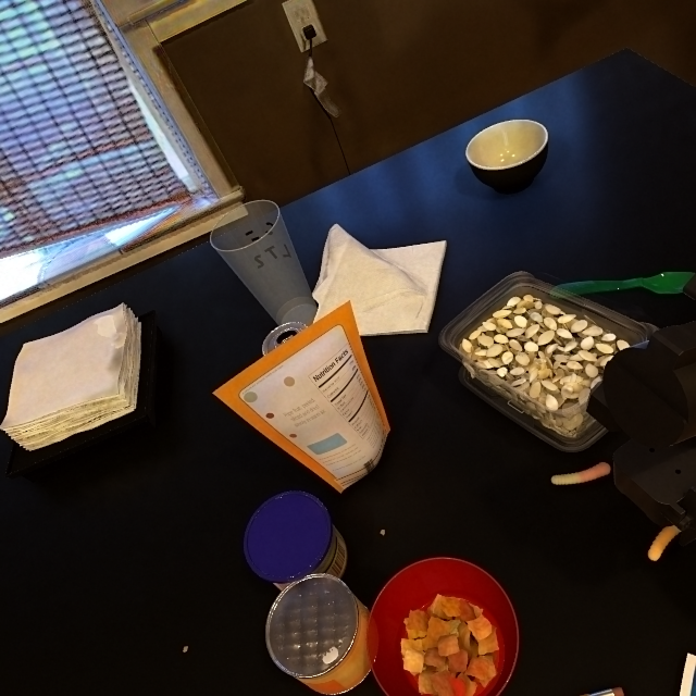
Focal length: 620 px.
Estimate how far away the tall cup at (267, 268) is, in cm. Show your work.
True size ≈ 7.8 cm
Edges: (240, 279), (297, 257)
Size in the image = sqrt((297 - 240)^2 + (279 - 257)^2) = 61 px
Depth = focal length * true size / size in the image = 620 * 7.8 / 61 = 79.3 cm
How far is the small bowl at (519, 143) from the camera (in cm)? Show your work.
True size ≈ 11.4 cm
Edges: (485, 184), (529, 120)
Size in the image = sqrt((529 - 485)^2 + (184 - 120)^2) = 78 px
Depth = focal length * true size / size in the image = 620 * 11.4 / 78 = 90.6 cm
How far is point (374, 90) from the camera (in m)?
1.588
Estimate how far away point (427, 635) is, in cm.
51.9
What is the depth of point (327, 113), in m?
1.552
